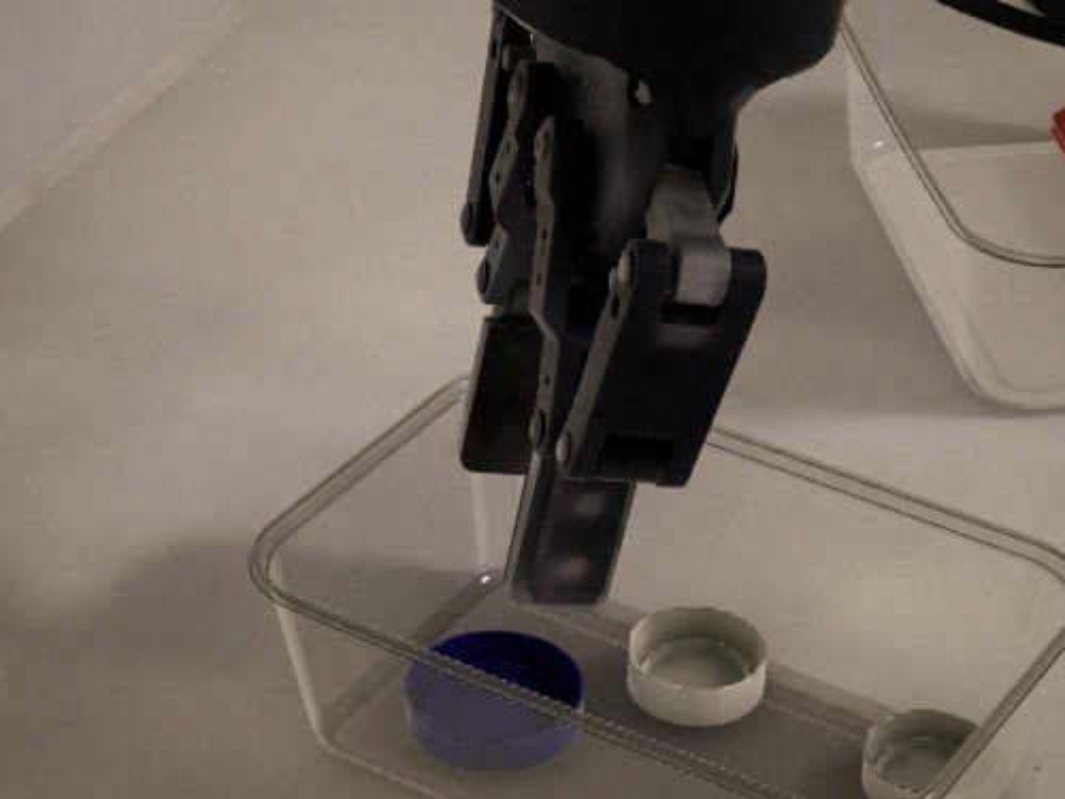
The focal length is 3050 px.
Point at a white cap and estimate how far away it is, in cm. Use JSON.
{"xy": [723, 672], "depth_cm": 71.9}
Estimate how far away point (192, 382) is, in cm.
82.7
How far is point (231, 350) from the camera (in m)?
0.841
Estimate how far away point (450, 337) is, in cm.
84.9
